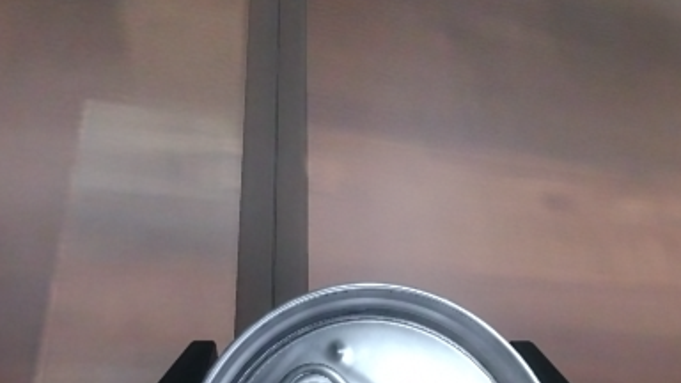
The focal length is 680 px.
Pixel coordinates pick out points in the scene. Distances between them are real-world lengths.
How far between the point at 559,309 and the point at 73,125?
6.68 inches

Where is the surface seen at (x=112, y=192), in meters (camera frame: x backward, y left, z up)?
(-0.202, 0.067, 0.000)

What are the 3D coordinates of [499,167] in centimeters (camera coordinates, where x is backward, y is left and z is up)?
(-25.3, -5.9, 0.9)

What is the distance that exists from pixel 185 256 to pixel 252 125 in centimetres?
5.0

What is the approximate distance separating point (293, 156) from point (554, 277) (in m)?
0.100

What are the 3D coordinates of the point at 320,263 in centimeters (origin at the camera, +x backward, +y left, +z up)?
(-21.4, 0.6, -2.2)

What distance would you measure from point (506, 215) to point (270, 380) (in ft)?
0.537

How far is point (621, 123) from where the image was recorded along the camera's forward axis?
0.929 feet

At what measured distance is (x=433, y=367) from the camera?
0.321ft

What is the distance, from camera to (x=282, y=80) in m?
0.237

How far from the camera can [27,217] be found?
0.627ft

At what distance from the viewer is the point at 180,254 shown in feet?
0.659

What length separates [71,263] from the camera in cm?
19.0

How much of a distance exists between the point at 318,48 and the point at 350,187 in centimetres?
5.6

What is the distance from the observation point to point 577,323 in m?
0.236

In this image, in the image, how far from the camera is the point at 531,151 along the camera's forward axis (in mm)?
261

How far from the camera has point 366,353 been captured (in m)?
0.098
